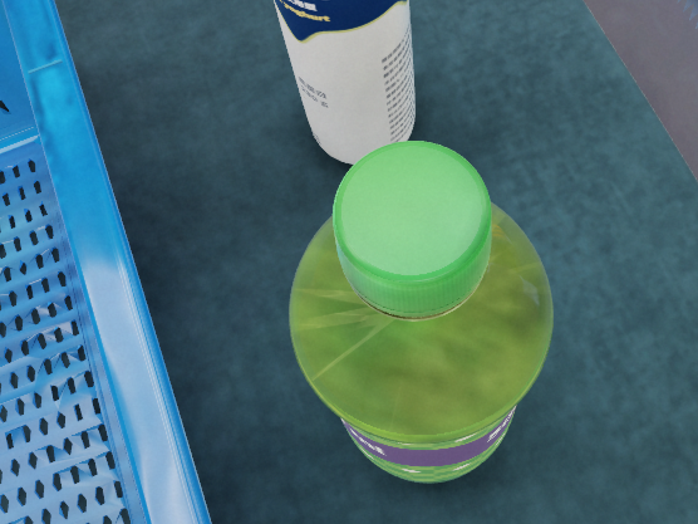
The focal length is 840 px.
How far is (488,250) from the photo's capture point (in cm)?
16.0

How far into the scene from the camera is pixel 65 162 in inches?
10.89

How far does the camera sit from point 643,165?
367 millimetres

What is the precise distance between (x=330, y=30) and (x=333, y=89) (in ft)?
0.124

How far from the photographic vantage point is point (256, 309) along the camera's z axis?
14.30 inches

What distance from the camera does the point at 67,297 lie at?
374 millimetres

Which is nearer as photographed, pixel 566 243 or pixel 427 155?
pixel 427 155

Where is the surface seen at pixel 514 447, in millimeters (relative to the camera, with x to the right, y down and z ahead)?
(65, 73, 333)

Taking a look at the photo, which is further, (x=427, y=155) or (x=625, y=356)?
(x=625, y=356)

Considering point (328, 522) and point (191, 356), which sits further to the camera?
point (191, 356)

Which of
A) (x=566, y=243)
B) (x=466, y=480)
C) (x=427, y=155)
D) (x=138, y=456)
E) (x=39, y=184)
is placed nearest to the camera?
(x=427, y=155)

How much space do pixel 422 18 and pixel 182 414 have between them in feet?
0.705

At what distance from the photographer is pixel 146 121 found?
40.1 centimetres

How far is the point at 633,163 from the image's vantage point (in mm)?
368

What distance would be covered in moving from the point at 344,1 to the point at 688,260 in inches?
7.28

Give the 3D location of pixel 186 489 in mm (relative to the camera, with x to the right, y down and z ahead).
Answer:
(-46, 64, 238)

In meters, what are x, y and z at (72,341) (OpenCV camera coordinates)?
(-0.119, 0.034, 0.364)

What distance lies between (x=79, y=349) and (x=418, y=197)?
0.253m

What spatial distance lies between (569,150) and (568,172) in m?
0.011

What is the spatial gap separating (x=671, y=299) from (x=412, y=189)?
0.751 feet

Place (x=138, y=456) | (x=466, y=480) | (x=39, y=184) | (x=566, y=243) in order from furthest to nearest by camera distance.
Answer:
(x=39, y=184), (x=566, y=243), (x=466, y=480), (x=138, y=456)

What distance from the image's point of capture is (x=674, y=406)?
332 mm

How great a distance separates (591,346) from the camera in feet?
1.126
